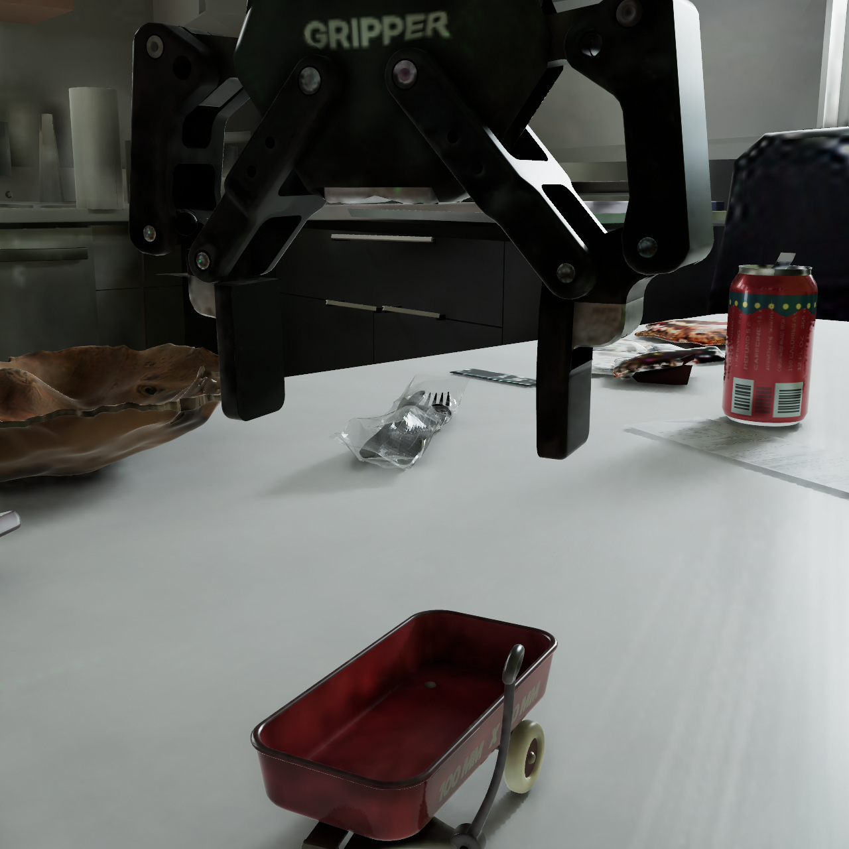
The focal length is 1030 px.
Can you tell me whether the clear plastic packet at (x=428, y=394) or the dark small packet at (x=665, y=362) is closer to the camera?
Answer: the clear plastic packet
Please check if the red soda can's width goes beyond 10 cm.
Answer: no
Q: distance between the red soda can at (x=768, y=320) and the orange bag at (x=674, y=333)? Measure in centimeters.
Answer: 48 cm
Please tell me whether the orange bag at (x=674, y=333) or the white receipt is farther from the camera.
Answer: the orange bag
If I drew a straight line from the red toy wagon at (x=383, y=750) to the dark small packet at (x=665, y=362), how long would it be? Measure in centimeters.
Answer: 75 cm
